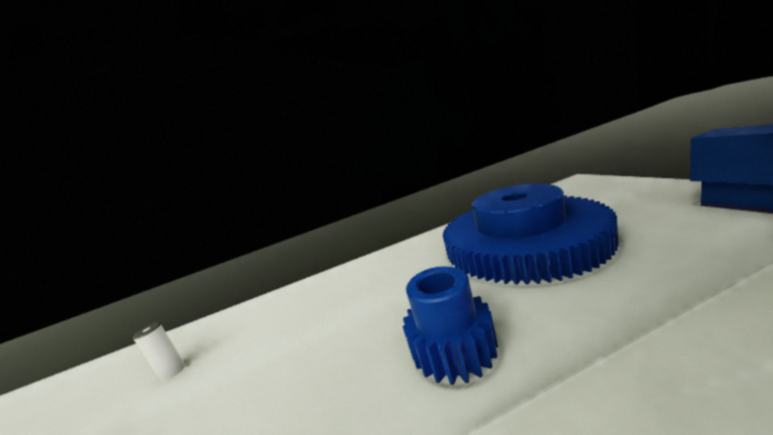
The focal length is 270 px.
Operator: In three-dimensional space, how far apart are the blue gear seen at (446, 313) and the large blue gear seen at (562, 229)? (in cm)
Robot: 6.1 cm.
Operator: Tell me if the blue gear seen at (446, 313) would slide into a 1 cm opening without touching the sides. (yes/no)
Robot: No.
Operator: For the large blue gear seen at (562, 229) and the blue gear seen at (446, 313), which is farther from the camera?
Robot: The large blue gear.
